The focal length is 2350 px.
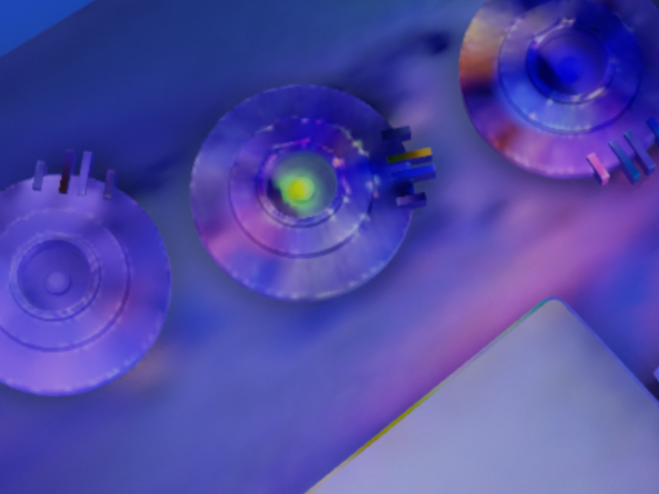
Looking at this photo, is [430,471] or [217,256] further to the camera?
[217,256]

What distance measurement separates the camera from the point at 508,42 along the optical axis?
54.1 cm

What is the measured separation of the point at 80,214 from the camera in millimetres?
532

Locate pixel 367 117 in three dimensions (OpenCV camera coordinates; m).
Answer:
(0.009, -0.030, 0.540)

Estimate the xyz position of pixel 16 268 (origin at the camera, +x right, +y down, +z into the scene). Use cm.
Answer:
(-7.0, 0.5, 52.7)

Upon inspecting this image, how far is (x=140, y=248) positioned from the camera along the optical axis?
532mm

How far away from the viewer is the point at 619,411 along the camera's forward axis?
50.2cm

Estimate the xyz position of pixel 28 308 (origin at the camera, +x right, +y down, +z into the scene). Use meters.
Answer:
(-0.067, 0.014, 0.524)

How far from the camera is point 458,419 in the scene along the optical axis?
0.502 m

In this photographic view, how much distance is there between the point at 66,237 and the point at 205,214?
0.104 ft

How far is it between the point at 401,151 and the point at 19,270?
90mm

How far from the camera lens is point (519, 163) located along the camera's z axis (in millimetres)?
538

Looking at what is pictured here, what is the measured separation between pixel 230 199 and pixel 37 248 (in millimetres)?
45

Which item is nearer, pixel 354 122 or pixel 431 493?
pixel 431 493

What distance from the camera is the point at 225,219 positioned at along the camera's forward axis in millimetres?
533

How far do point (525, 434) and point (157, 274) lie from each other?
92 mm

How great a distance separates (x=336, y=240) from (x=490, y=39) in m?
0.061

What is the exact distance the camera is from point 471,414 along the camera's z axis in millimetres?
502

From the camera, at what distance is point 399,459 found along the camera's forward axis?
1.641 feet

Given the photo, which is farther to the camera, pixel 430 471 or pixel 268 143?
pixel 268 143

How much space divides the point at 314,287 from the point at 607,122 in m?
0.077
